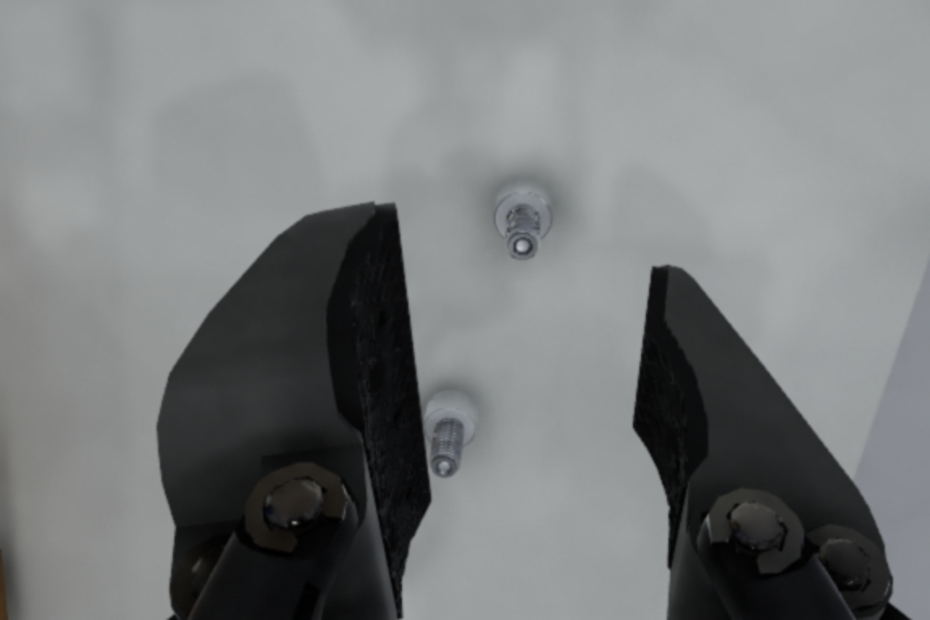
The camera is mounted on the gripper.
Aligning the TCP with the point at x=7, y=501 requires a shift to the left.
Aligning the TCP with the point at x=572, y=226 requires a shift to the right.
The approach-axis offset between the TCP and the small metal fastener at x=533, y=204 is 5 centimeters.
The gripper's remaining advance to be level with the point at x=572, y=226 is 5 centimeters.
In camera coordinates, the point at x=7, y=501 has a depth of 23 centimeters.
